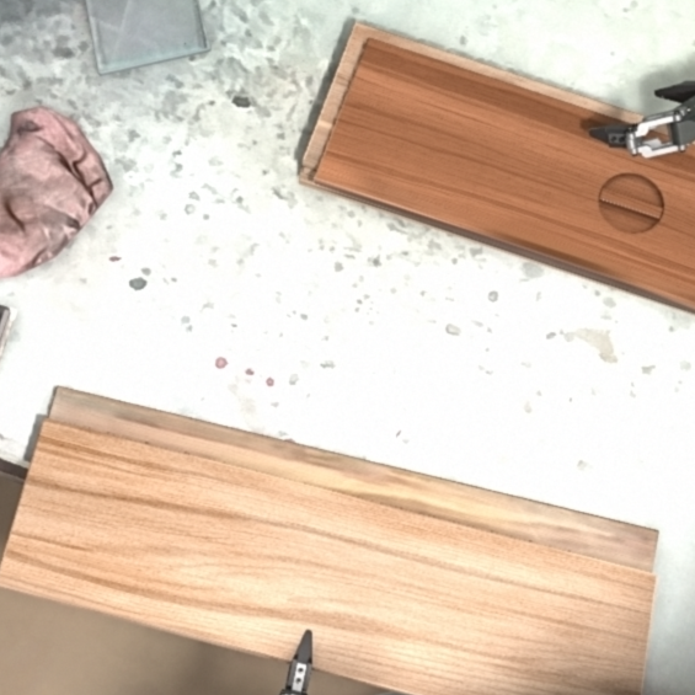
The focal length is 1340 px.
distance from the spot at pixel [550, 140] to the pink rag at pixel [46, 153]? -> 0.55 m
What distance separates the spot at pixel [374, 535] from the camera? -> 1.36 m
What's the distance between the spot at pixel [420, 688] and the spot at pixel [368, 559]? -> 0.14 m
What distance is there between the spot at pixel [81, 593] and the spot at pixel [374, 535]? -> 0.30 m
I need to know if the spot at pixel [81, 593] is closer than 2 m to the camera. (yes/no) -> Yes
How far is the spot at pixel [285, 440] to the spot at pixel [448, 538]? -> 0.20 m
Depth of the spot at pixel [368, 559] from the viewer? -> 1.35 m
